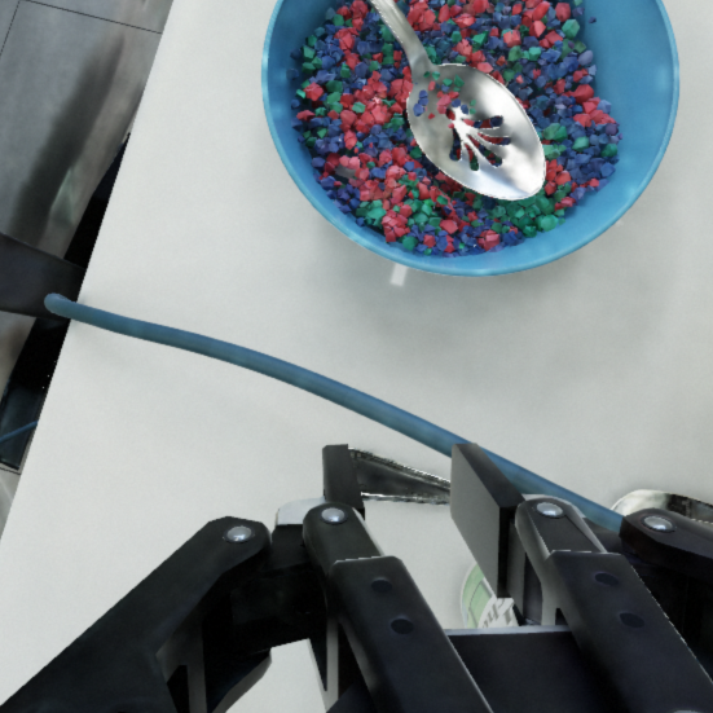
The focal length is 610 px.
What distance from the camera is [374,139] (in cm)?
27.4

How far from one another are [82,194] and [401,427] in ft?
3.777

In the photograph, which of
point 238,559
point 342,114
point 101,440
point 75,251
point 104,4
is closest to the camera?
point 238,559

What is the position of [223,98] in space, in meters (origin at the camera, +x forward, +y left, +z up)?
(0.317, 0.072, 0.140)

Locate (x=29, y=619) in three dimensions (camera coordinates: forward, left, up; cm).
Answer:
(30.3, 16.3, -13.0)

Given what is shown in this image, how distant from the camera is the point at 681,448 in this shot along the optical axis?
0.322 m

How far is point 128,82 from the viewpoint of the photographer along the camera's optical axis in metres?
1.178

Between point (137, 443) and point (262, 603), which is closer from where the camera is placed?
point (262, 603)

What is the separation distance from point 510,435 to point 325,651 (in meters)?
0.216

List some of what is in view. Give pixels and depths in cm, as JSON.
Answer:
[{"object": "blue cable", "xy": [378, 414], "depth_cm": 23.1}, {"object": "silver spoon", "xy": [515, 172], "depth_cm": 28.3}, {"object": "blue bowl", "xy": [620, 43], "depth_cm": 27.9}]

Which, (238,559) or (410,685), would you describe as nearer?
(410,685)

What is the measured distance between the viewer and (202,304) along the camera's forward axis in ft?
1.026

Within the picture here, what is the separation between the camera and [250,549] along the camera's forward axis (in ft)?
0.364

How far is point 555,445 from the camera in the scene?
1.047 feet

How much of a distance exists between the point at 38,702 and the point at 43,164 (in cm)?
131.4

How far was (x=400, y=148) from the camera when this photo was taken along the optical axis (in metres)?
0.278

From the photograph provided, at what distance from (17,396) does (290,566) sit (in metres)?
1.032

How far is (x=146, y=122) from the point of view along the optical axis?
314 mm
